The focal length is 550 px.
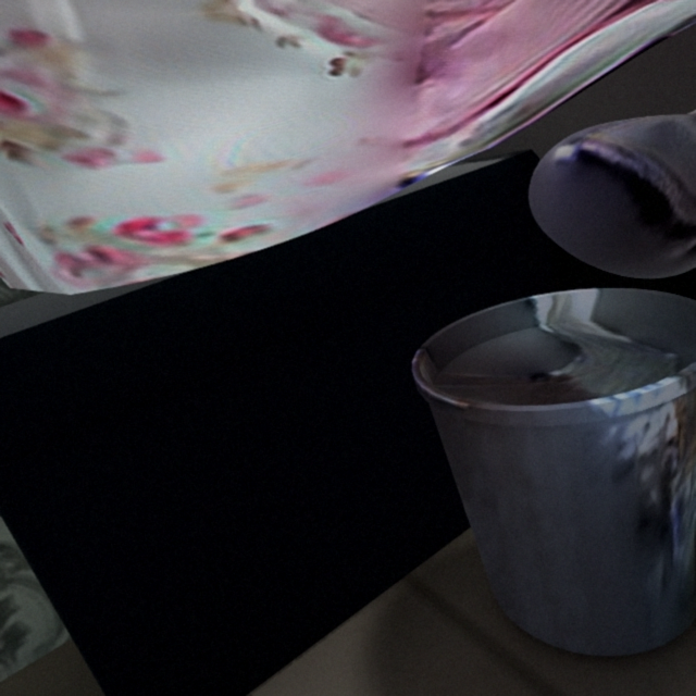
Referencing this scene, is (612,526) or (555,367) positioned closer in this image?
(612,526)

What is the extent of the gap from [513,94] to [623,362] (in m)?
0.256

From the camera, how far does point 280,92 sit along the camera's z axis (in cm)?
38.6

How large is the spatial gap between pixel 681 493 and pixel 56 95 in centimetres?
51.4

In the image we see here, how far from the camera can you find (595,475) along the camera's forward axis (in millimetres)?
385

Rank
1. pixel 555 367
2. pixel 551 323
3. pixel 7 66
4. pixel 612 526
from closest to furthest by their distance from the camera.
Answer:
pixel 7 66, pixel 612 526, pixel 555 367, pixel 551 323

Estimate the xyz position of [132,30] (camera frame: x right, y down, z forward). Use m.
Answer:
(-0.148, -0.218, 0.379)

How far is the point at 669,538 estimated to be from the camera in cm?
41.6

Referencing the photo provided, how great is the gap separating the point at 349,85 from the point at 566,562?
15.34 inches

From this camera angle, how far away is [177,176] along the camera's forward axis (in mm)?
377

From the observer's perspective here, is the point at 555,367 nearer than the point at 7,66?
No

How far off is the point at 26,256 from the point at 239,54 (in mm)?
211

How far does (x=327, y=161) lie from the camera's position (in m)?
0.373

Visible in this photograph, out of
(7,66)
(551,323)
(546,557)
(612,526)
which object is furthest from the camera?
(551,323)

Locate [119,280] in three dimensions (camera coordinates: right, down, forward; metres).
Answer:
(-0.147, -0.044, 0.353)

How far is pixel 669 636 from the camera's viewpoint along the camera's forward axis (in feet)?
1.505

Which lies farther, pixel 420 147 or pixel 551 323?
pixel 551 323

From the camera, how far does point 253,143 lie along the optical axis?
38.3 centimetres

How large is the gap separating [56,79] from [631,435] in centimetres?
44.7

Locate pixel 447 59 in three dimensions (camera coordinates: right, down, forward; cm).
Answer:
(6.5, -18.8, 36.0)

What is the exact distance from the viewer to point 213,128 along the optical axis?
384mm

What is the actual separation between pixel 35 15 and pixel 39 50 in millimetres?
22

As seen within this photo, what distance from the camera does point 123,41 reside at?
1.235 feet
